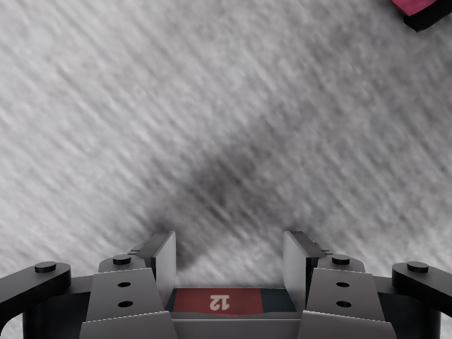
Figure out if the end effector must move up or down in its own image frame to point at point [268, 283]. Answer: down
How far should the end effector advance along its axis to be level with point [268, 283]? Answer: 12 mm
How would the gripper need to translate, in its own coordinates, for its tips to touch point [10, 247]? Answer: left 90 mm / up 3 mm / forward 8 mm
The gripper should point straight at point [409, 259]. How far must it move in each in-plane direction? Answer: right 75 mm / down 3 mm
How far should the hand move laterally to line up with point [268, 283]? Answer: right 17 mm
